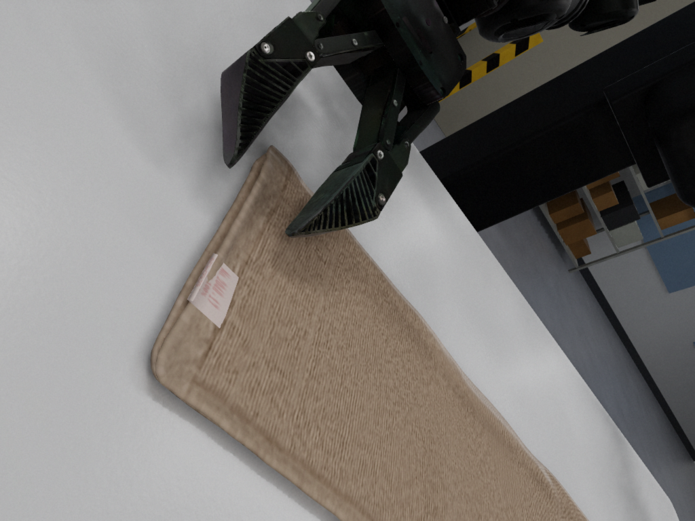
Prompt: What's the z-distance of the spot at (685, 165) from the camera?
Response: 73cm

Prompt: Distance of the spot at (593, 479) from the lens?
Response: 60cm

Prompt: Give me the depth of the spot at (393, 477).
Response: 28cm

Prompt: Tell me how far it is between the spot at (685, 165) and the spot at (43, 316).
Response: 82cm

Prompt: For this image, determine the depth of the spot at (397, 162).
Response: 30cm

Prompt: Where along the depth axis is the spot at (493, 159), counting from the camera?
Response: 96cm

